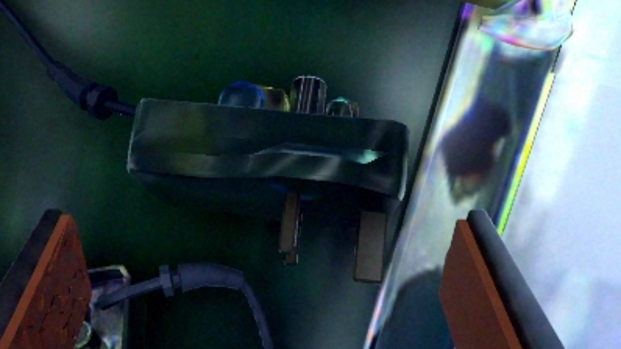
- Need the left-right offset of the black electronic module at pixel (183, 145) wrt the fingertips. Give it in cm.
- 2.1 centimetres to the left
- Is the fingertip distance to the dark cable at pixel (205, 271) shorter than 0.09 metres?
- Yes
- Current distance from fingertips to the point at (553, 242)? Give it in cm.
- Approx. 9.8 centimetres
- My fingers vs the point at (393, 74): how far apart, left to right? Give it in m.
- 0.040 metres to the right
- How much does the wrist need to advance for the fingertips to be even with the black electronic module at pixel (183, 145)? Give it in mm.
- Approx. 25 millimetres
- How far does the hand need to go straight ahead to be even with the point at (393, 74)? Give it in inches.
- Approx. 2.8 inches
